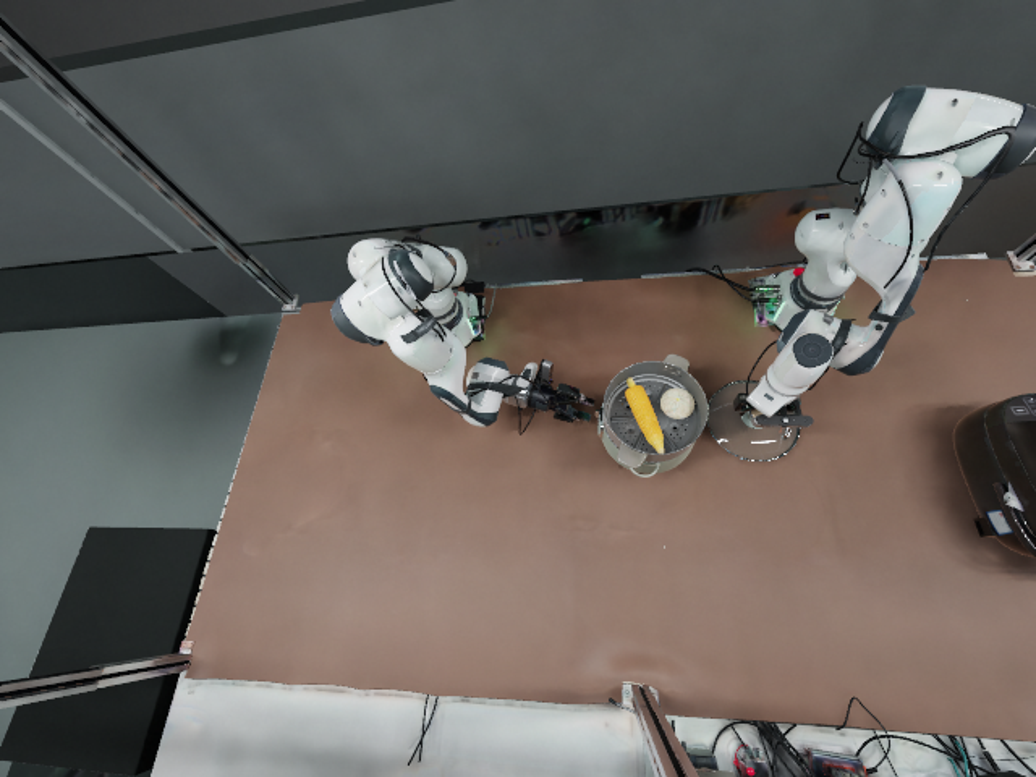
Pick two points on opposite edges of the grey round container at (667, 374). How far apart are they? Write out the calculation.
True span ≈ 25.4 cm
Edges: (605, 427), (703, 394)
Span in the image = sqrt((703 - 605)^2 + (427 - 394)^2) = 103 px
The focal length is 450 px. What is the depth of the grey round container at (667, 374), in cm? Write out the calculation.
Distance from the camera = focal length * true span / span in the image = 450 * 25.4 / 103 = 111.0 cm
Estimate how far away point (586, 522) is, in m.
1.207
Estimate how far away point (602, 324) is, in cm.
144.4
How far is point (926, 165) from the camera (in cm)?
68.4
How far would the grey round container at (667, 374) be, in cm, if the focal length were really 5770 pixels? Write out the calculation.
Distance from the camera = focal length * true span / span in the image = 5770 * 25.4 / 103 = 1422.9 cm
